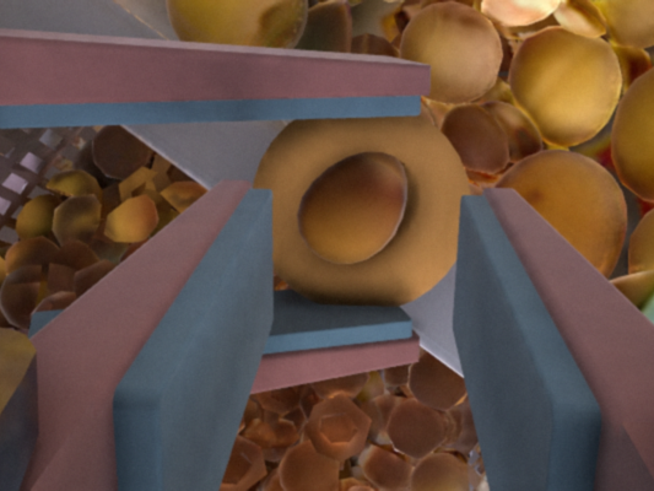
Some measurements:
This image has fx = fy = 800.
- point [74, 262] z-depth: 43.3 cm
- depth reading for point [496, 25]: 21.6 cm
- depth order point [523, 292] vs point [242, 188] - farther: Point [242, 188]
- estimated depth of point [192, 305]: 6.7 cm
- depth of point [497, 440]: 7.1 cm
